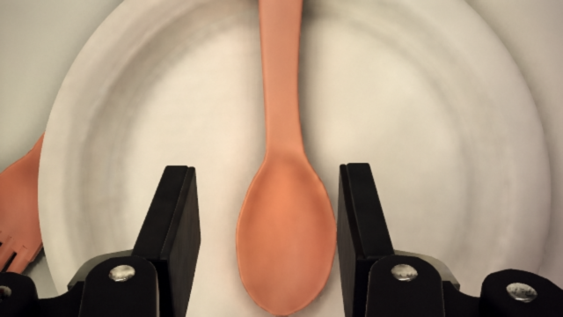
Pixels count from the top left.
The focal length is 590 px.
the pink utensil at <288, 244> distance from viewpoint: 215 millimeters
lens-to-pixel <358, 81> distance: 222 millimeters
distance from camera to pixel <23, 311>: 92 millimeters
